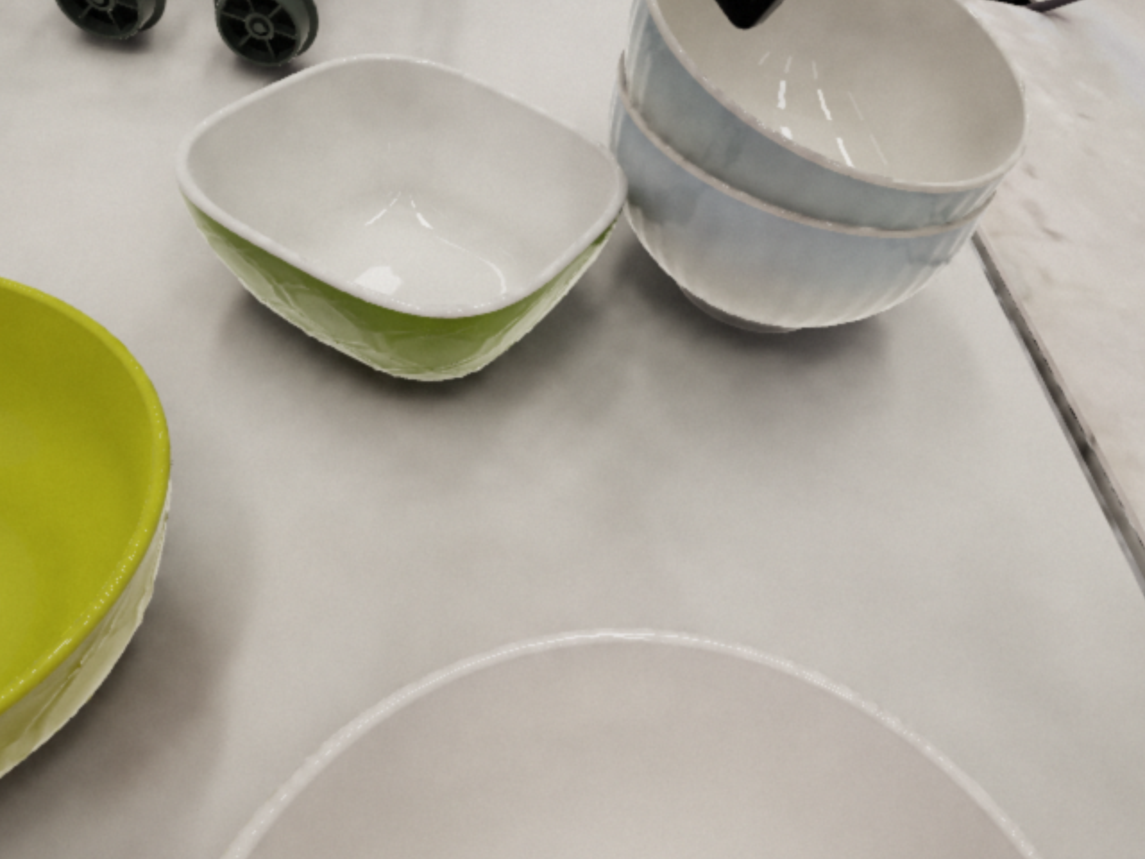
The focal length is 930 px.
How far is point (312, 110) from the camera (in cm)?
26.8
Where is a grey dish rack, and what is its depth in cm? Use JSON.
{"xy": [269, 20], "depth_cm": 32.5}
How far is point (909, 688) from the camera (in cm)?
22.7
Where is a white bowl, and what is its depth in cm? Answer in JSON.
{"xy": [843, 274], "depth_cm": 24.8}
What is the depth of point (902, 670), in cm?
23.0
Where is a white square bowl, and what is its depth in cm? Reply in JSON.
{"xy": [419, 154], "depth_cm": 29.2}
